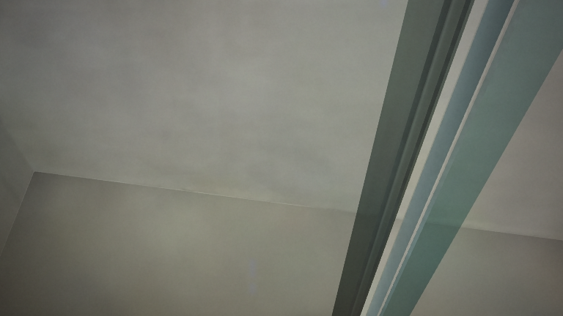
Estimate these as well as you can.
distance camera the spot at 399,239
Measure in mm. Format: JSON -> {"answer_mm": 118}
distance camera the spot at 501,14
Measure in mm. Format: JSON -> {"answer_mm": 64}
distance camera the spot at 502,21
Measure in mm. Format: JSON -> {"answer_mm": 63}
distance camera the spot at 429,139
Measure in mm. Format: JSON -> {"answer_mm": 1300}
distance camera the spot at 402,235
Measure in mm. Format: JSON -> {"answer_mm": 114}
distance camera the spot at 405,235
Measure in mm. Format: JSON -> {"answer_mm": 111}
